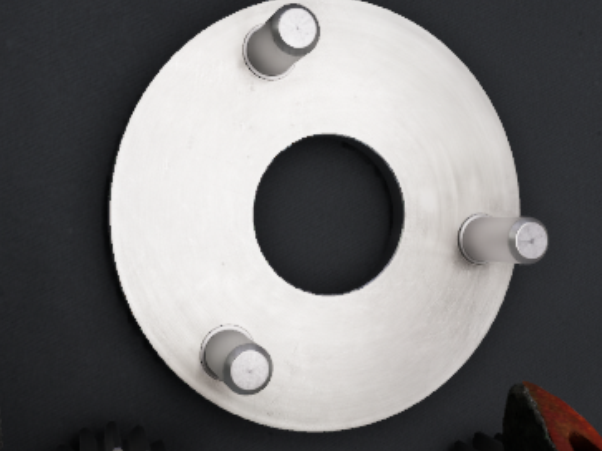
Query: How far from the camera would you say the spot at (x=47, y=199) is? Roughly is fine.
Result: 19 cm.
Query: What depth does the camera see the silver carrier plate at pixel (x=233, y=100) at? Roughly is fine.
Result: 20 cm.
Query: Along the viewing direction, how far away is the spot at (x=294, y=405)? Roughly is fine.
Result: 21 cm.
